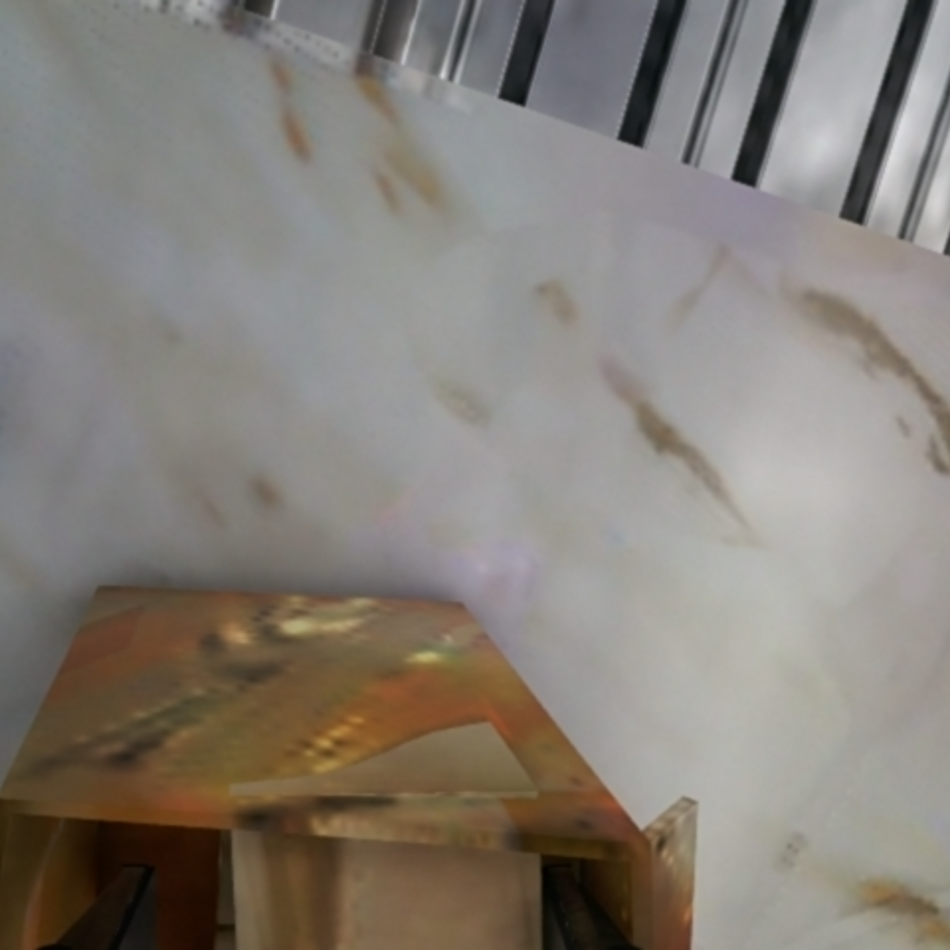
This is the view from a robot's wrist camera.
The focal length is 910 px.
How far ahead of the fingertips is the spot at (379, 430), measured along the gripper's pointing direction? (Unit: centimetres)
10.0 centimetres.
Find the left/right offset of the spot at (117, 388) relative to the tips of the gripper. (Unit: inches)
Left by 2.8 inches.
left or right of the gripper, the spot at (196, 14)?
Left.
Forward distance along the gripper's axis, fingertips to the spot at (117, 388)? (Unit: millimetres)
88 millimetres.
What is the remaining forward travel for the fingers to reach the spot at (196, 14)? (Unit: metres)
0.091 metres.
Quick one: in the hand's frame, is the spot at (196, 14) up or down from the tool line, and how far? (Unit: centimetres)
Up by 20.9 centimetres.
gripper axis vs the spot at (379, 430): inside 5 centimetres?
No.
